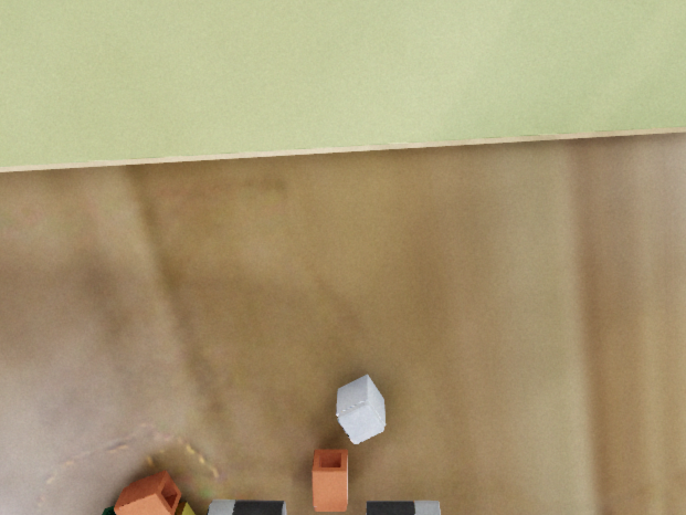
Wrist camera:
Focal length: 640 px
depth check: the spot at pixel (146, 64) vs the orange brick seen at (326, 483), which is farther orange brick seen at (326, 483)
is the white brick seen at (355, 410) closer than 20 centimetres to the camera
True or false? true
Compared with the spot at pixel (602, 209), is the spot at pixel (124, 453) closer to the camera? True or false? false
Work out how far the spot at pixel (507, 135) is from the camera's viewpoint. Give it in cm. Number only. 11.6
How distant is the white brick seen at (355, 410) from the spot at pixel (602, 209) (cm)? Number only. 6.4
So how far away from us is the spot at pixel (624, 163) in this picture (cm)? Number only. 12.2
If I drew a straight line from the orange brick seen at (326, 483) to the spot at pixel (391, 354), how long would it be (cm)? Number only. 3.2
